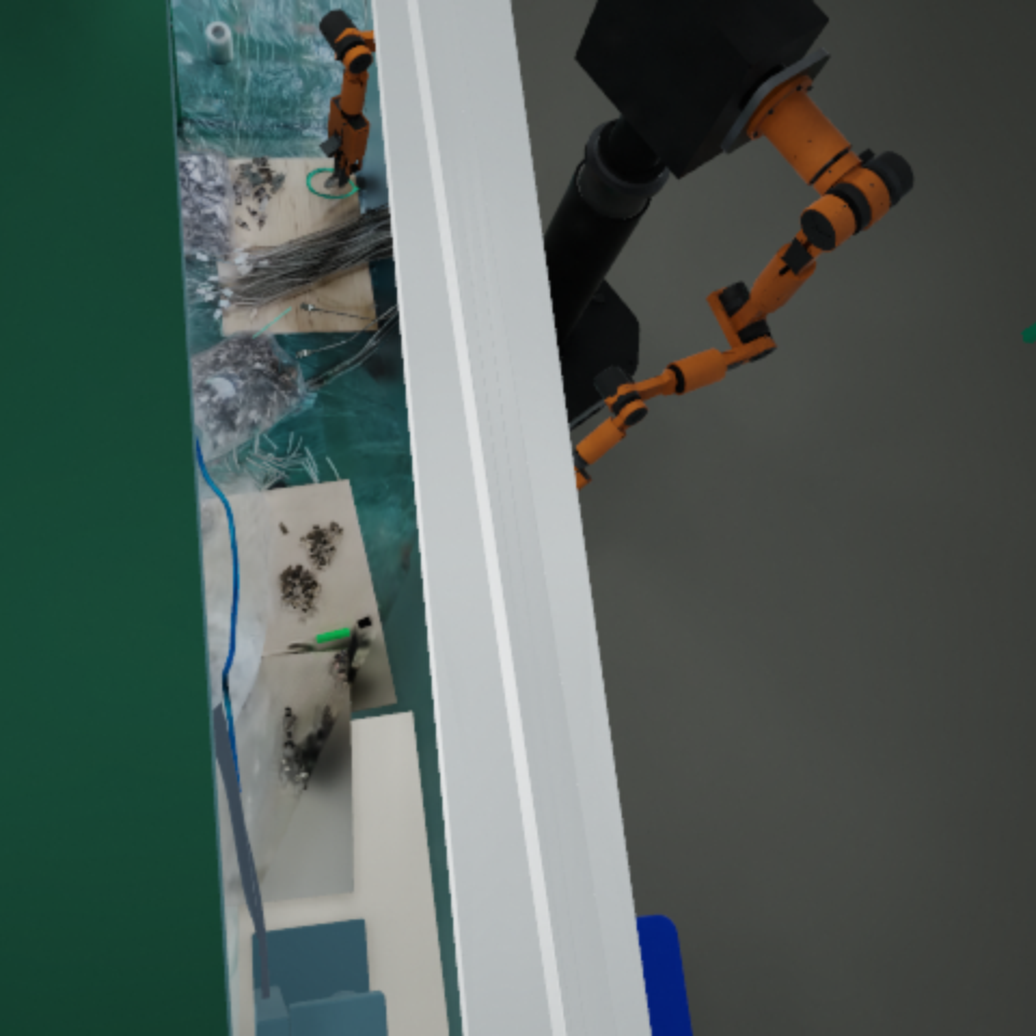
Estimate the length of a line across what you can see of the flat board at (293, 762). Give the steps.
Actual span ≈ 39.7 cm
Edge pixels: (290, 654), (298, 897)
Span in the image = √((298 − 290)² + (897 − 654)²) = 243 px
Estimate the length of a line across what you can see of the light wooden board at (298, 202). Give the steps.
Actual span ≈ 25.1 cm
Edge pixels: (233, 208), (358, 197)
Span in the image = √((358 − 233)² + (208 − 197)²) = 125 px
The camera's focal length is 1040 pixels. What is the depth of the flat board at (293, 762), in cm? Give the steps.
Distance from the camera = focal length × actual span / span in the image = 1040 × 39.7 / 243 = 169.9 cm
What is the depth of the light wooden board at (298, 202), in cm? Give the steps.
Distance from the camera = focal length × actual span / span in the image = 1040 × 25.1 / 125 = 208.8 cm
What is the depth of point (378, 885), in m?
1.725
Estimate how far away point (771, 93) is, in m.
1.514
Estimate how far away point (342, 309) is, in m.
2.045
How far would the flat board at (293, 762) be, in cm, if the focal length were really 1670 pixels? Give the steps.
Distance from the camera = focal length × actual span / span in the image = 1670 × 39.7 / 243 = 272.8 cm
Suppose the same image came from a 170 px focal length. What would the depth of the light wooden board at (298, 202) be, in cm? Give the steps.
Distance from the camera = focal length × actual span / span in the image = 170 × 25.1 / 125 = 34.1 cm
